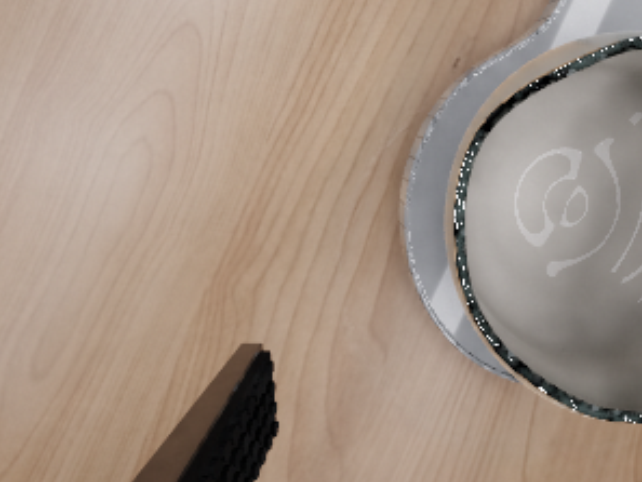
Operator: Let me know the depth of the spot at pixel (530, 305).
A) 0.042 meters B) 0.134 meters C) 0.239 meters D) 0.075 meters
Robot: C) 0.239 meters
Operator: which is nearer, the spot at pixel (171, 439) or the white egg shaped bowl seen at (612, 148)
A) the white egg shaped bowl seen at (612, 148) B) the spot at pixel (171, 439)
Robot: B) the spot at pixel (171, 439)
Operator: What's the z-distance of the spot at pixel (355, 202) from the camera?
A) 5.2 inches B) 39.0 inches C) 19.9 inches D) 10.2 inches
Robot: D) 10.2 inches
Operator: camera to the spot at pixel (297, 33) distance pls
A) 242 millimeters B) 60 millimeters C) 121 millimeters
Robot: A) 242 millimeters
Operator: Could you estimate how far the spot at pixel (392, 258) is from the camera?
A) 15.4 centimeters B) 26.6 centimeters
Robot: B) 26.6 centimeters
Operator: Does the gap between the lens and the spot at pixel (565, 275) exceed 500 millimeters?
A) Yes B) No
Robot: B) No
